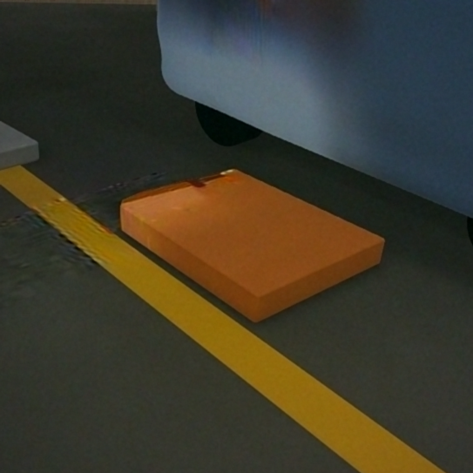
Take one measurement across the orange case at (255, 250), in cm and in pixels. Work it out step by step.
True size ≈ 26.3 cm
Edges: (135, 194), (331, 286)
Apparent size = √((331 − 135)² + (286 − 194)²) = 217 px
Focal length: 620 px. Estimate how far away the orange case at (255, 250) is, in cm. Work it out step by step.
Depth = focal length × true size ÷ apparent size = 620 × 26.3 ÷ 217 = 75.1 cm
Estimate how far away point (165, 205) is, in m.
0.742
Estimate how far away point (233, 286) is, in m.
0.627
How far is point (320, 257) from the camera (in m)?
0.682
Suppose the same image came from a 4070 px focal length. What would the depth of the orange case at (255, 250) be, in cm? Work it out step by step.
Depth = focal length × true size ÷ apparent size = 4070 × 26.3 ÷ 217 = 493.3 cm
